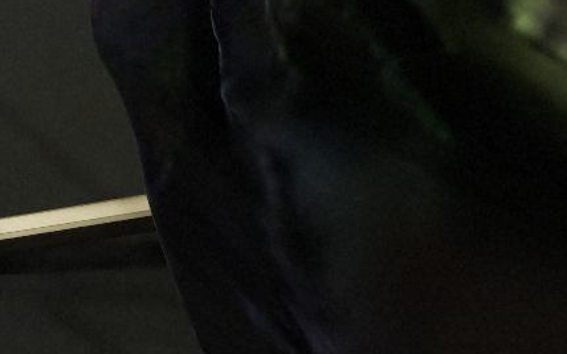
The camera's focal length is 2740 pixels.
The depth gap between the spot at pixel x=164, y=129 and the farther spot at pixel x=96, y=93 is 1.11 m.
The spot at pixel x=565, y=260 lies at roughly 1.53 m from the camera.
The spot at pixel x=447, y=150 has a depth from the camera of 1.44 m.
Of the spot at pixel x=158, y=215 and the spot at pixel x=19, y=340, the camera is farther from the spot at pixel x=19, y=340.
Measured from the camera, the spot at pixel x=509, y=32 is 1.41 m away.
